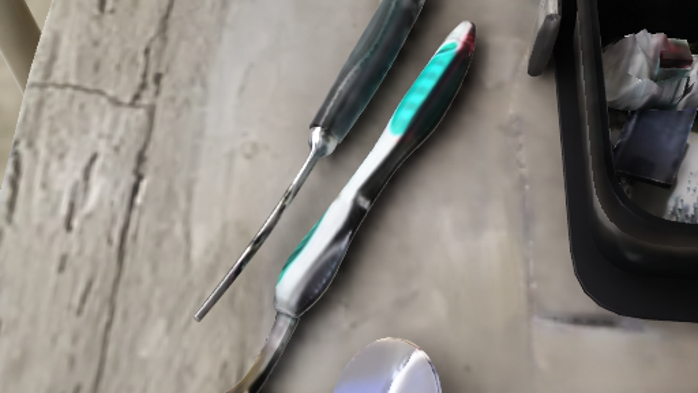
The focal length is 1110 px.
### The spot at (x=381, y=365) and the screwdriver seen at (x=383, y=29): which of them is farther from the lens?
The screwdriver seen at (x=383, y=29).

### What's the spatial distance between the screwdriver seen at (x=383, y=29) and the spot at (x=400, y=163)? A rough figure will do.
0.05 metres.

### Find the distance between the spot at (x=262, y=214) and the camera. A rough figure will do.
0.33 metres.

### Estimate the distance that separates the spot at (x=52, y=98) and the spot at (x=524, y=158). A rough figure will do.
0.15 metres.

### how far is it the spot at (x=381, y=365) to the spot at (x=432, y=198)
A rough figure will do.
0.06 metres.

### Checking: how far is the spot at (x=432, y=198) from my camera right now? A rough figure will do.
0.33 metres.

